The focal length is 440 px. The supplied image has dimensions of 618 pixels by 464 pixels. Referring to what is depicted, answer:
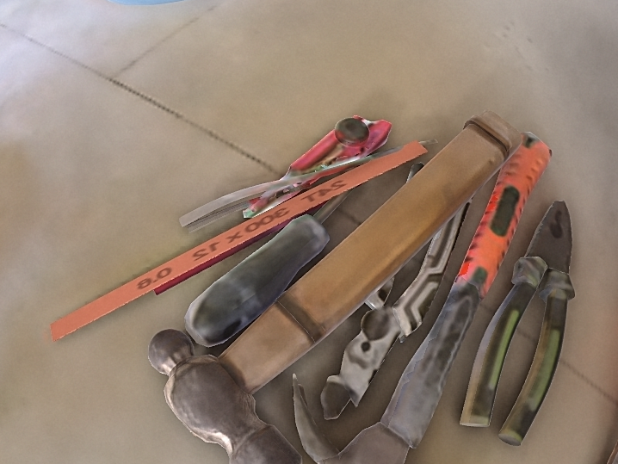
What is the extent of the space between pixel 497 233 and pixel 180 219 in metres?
0.22

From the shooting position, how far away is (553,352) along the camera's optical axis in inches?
9.70

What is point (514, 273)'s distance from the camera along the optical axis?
286 millimetres

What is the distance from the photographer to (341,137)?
0.33 meters

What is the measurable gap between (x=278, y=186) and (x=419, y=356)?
146 millimetres

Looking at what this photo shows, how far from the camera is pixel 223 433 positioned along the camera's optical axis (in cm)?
21.1

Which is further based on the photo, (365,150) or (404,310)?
(365,150)

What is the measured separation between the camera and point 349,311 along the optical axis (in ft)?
0.81

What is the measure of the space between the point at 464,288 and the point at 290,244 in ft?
0.37

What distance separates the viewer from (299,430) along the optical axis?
216 millimetres

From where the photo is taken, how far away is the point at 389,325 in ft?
0.86

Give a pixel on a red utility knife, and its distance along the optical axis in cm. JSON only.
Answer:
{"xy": [320, 162], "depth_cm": 32.2}

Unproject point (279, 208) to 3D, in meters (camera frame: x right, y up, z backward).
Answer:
(-0.021, 0.016, -0.303)

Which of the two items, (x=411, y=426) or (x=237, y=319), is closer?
(x=411, y=426)

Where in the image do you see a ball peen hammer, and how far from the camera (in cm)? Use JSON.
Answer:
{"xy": [217, 400], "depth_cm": 21.5}

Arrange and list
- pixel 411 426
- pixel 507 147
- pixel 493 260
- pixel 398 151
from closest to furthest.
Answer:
pixel 411 426, pixel 493 260, pixel 507 147, pixel 398 151

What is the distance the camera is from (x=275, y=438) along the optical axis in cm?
21.3

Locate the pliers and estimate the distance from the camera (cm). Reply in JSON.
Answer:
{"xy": [551, 240], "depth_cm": 29.5}

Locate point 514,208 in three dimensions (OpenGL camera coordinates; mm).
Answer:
(148, 18, -293)

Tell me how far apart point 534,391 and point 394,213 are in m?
0.14
